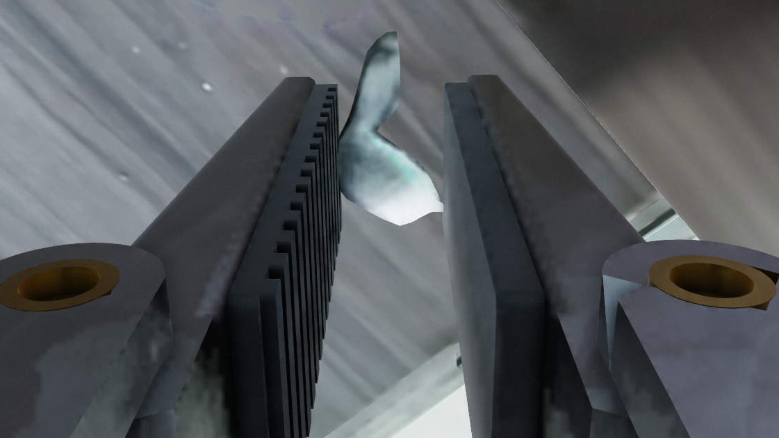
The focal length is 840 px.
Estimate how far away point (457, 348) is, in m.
0.292
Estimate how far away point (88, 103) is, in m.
0.257
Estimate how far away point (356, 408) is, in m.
0.295
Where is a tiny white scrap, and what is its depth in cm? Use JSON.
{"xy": [404, 181], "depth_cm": 11.1}
